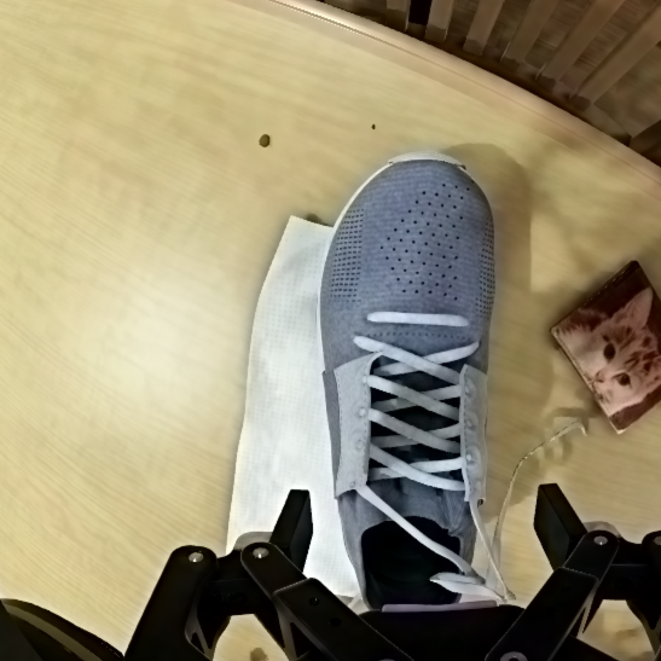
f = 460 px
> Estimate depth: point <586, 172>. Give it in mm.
252
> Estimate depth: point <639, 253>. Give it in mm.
256
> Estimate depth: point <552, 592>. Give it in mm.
93
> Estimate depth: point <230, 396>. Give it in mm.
316
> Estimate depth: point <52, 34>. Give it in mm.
288
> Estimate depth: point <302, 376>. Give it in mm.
303
